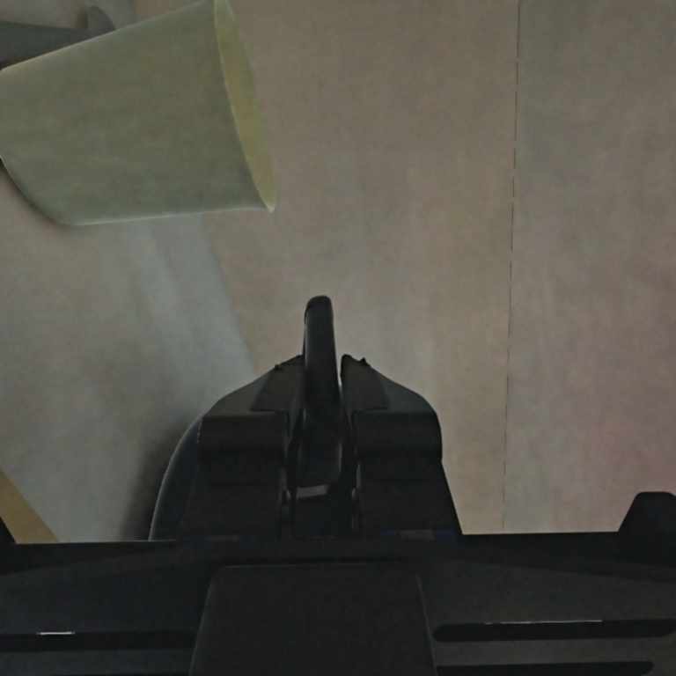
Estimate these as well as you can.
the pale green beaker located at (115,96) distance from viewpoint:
0.151 m
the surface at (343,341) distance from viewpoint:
0.475 m
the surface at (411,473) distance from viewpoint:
0.086 m
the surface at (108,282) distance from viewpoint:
0.224 m
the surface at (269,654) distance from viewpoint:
0.049 m
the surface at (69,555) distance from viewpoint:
0.088 m
